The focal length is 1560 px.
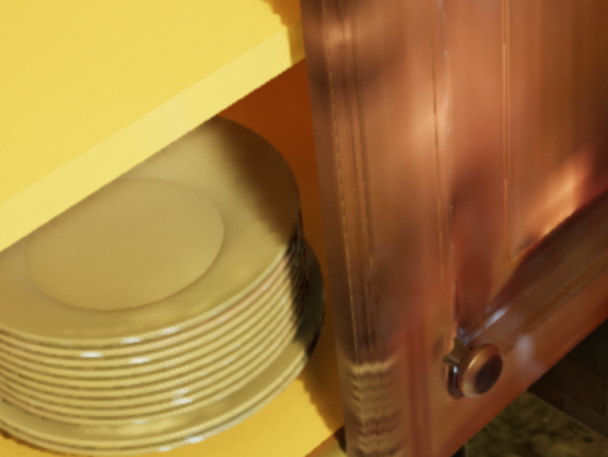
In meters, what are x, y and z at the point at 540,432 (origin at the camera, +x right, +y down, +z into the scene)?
(0.231, 0.199, 1.538)

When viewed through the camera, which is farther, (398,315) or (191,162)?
(191,162)

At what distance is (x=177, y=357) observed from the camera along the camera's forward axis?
766 millimetres

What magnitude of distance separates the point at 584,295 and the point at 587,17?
0.18 m

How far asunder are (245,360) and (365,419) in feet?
0.22

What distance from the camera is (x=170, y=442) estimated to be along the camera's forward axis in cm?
79.1

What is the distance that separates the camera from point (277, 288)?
0.79 meters

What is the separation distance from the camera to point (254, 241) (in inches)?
31.63

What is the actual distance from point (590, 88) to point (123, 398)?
0.924 ft

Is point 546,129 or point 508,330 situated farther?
point 508,330

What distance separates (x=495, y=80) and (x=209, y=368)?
0.20 m

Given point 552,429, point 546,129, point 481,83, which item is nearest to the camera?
point 481,83

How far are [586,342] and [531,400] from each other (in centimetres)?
13.0

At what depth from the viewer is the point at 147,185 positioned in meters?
0.87

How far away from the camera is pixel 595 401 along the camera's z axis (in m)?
1.50

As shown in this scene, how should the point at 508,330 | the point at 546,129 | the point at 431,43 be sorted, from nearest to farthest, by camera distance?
the point at 431,43, the point at 546,129, the point at 508,330

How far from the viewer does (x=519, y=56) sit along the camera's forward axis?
0.73 metres

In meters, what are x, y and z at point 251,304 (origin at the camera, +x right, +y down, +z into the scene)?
(-0.026, 0.038, 0.780)

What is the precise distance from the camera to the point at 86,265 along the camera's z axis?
822 millimetres

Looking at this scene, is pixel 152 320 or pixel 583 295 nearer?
pixel 152 320

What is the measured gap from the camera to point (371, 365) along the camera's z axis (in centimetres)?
75.1

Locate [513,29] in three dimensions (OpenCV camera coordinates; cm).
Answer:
(9.6, -9.1, 71.8)

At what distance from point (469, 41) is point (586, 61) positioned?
0.10 m
